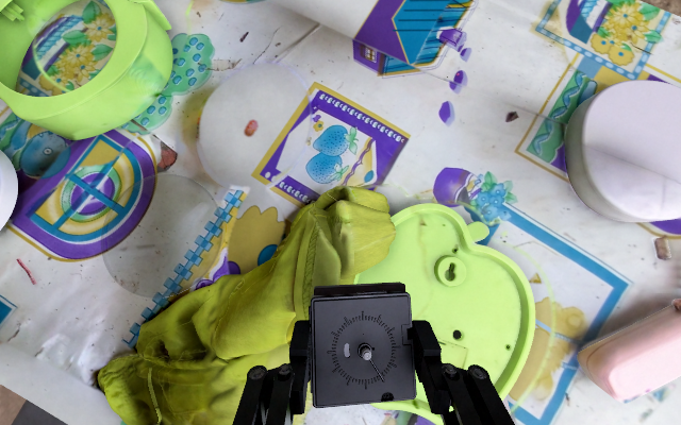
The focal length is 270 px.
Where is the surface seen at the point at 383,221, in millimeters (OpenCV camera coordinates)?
(35, 7, 222)

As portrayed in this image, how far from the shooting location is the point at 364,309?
0.124 m

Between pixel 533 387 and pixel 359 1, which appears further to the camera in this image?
pixel 359 1

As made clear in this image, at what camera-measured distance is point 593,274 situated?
0.249m

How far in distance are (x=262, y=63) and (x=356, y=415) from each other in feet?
1.183

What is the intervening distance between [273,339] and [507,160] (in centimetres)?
26.4

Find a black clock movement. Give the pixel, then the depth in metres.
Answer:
[366, 327], 0.123 metres

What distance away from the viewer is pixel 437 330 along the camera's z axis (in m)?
0.229

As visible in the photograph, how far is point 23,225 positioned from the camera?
270 mm

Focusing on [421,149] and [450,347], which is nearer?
[450,347]

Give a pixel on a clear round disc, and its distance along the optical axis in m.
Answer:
[148, 226], 0.269 m

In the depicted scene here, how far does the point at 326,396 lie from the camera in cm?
11.8

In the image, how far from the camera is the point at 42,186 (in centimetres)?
27.7

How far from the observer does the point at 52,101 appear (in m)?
0.243

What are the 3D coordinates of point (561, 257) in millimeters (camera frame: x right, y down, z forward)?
(205, 42, 252)

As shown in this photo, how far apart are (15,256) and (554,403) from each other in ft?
1.712

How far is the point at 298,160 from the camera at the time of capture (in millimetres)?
271

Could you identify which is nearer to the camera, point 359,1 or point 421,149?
point 421,149

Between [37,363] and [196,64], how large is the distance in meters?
0.329
